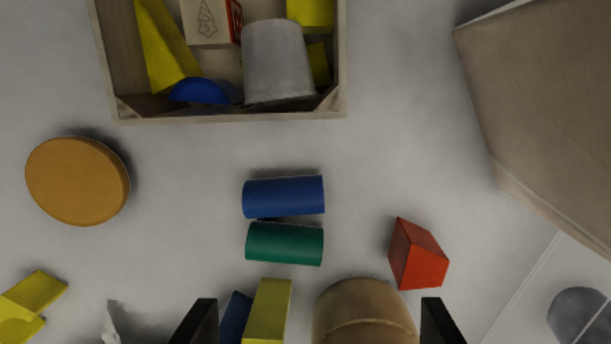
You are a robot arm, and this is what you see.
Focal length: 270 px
With the gripper opened to 0.72 inches, will the green cylinder at (x=310, y=246) fit between the fingers?
Nope.
With the gripper opened to 0.72 inches, will the blue cylinder at (x=255, y=197) fit between the fingers?
Nope.
What is the longest dimension of the blue cylinder at (x=255, y=197)? (in inches) Tell me briefly.
Maybe 2.4 inches.
I'd like the distance from the camera to the yellow block at (x=277, y=293). (in inches) Tell me briefly.
Around 9.1 inches.
